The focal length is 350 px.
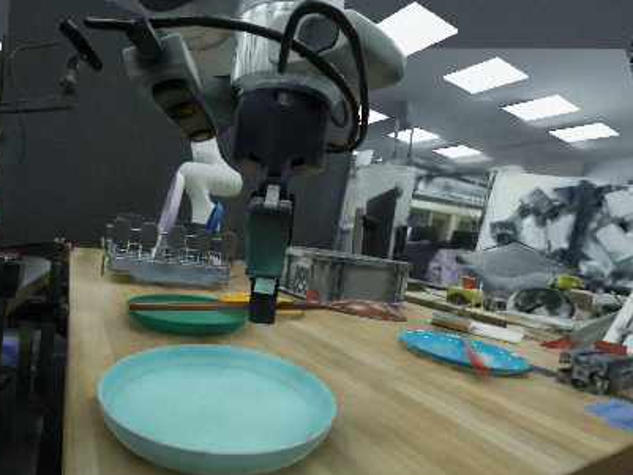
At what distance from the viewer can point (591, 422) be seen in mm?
401

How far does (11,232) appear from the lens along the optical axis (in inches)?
48.22

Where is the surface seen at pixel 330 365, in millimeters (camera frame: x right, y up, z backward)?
(7, -160, -424)

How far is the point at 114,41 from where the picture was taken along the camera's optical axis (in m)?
1.449

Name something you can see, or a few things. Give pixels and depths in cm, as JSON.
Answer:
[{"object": "blue plate", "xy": [444, 343], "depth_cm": 63.6}, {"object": "drying rack", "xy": [128, 234], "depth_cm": 70.4}, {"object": "light turquoise plate", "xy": [228, 418], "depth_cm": 25.0}, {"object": "brown spoon", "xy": [349, 305], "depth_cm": 28.8}]

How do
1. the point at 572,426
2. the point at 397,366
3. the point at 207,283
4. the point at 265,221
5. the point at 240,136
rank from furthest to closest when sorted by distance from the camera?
the point at 207,283 → the point at 397,366 → the point at 572,426 → the point at 240,136 → the point at 265,221

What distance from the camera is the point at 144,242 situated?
0.723 meters

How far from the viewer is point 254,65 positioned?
0.254 m

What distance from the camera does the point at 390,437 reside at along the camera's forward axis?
0.921 ft

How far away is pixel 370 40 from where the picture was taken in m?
0.228

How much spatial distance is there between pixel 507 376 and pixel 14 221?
1661 mm

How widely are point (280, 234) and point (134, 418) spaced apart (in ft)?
0.552

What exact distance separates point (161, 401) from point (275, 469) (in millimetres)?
112

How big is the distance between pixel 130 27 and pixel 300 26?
4.20 inches

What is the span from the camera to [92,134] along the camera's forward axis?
4.604 feet

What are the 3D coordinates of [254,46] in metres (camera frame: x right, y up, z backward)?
(-0.050, 0.129, -0.255)

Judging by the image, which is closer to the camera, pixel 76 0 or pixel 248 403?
pixel 248 403

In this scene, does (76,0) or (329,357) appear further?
(76,0)
